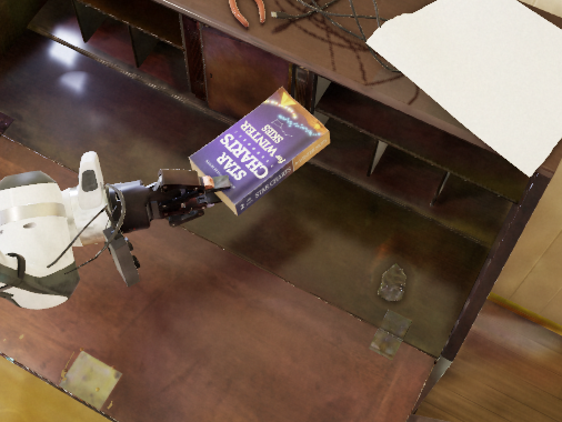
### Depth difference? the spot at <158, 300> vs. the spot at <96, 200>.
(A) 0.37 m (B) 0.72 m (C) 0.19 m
C

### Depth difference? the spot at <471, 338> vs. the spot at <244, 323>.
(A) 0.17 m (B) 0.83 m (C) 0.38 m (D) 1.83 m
B

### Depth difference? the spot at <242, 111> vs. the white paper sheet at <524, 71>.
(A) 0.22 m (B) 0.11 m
A

